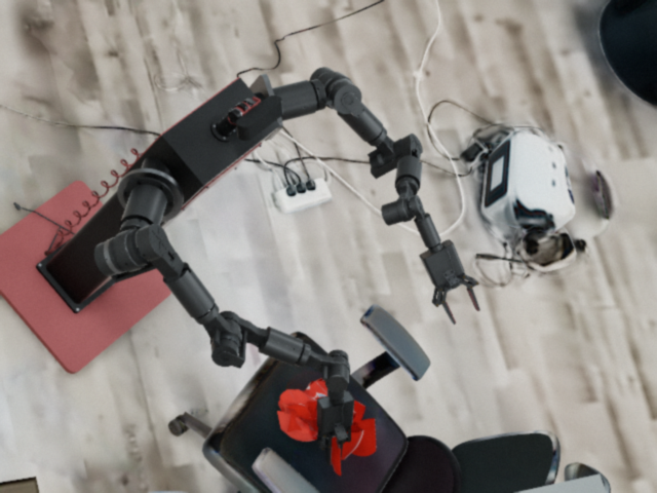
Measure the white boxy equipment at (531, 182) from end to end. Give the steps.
Real size ≈ 35.4 cm
Edges: (526, 230), (537, 135)
Size in the image = √((537 - 526)² + (230 - 135)²) = 96 px
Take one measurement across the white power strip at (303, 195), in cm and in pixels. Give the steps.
Real size ≈ 8.8 cm
Edges: (299, 182), (307, 207)
Size in the image = √((307 - 299)² + (207 - 182)²) = 26 px
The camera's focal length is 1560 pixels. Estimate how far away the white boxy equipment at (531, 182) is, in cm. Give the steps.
Distance from the camera = focal length · real size / size in the image = 1560 · 35.4 / 96 = 575.2 cm
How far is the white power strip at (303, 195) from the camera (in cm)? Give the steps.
Distance from the camera = focal length · real size / size in the image = 1560 · 8.8 / 26 = 528.0 cm
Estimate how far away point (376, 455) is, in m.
4.56
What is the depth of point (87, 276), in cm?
462.2
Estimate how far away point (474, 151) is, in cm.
583.2
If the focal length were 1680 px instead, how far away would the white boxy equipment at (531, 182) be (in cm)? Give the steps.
Distance from the camera = focal length · real size / size in the image = 1680 · 35.4 / 96 = 619.5 cm
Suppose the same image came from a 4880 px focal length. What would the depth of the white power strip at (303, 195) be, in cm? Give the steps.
Distance from the camera = focal length · real size / size in the image = 4880 · 8.8 / 26 = 1651.7 cm
